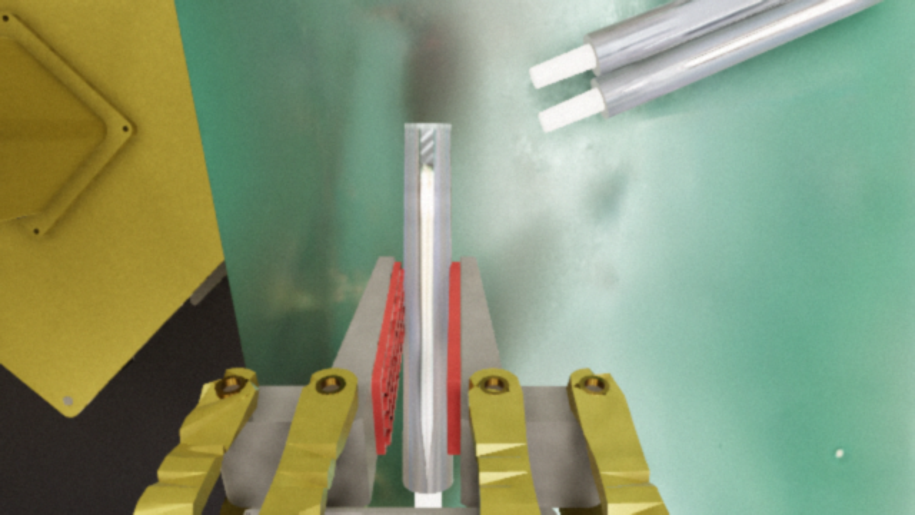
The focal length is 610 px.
| fingertips to the clear tube seen at 659,35 | 5.0in |
